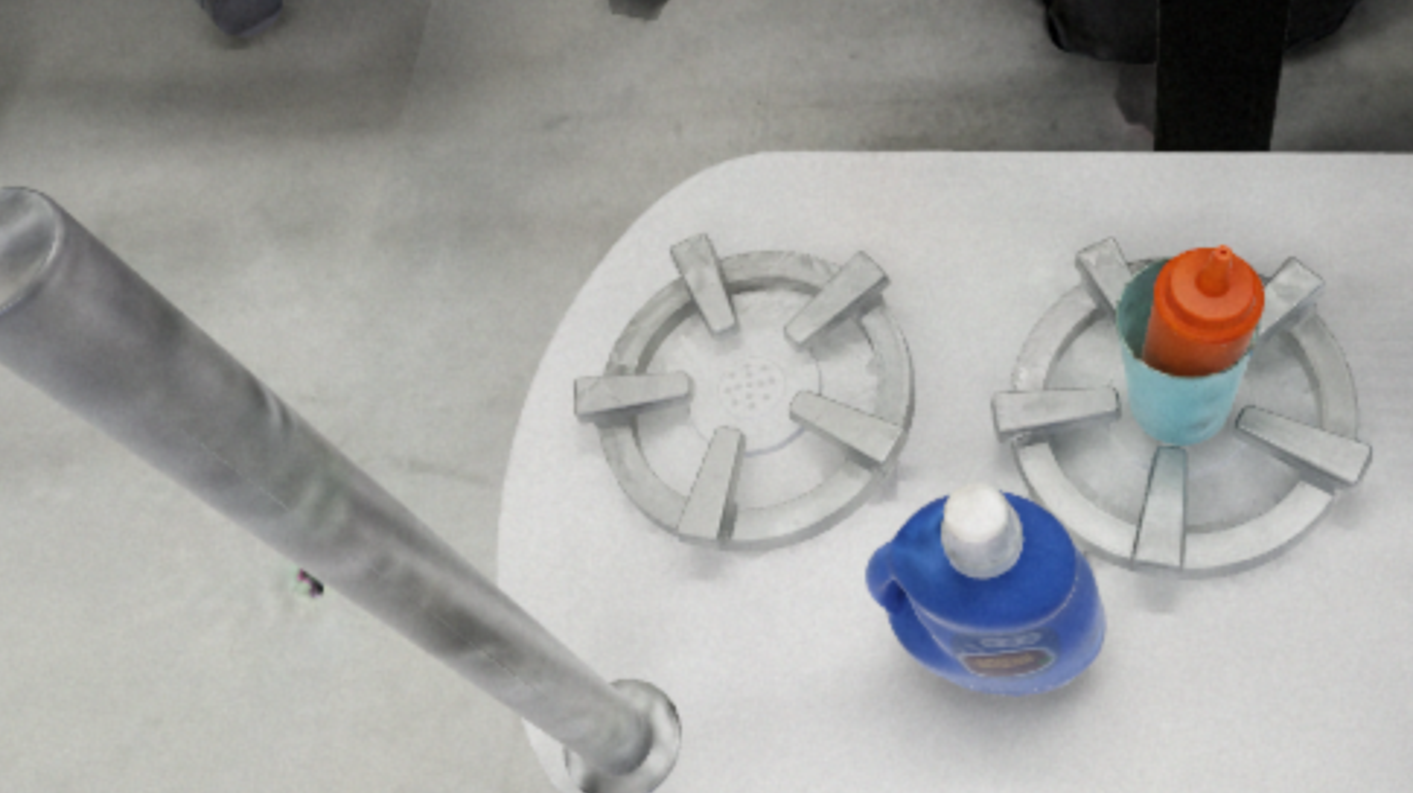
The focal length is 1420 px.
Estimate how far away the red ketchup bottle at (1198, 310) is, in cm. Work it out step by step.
Actual span ≈ 3.4 cm
Edge pixels: (1153, 302), (1258, 322)
Apparent span = √((1258 − 1153)² + (322 − 302)²) = 107 px
Distance = focal length × actual span ÷ apparent span = 1420 × 3.4 ÷ 107 = 45.1 cm
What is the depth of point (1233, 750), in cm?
49.0
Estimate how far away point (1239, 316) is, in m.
0.453
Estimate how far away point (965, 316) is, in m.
0.590
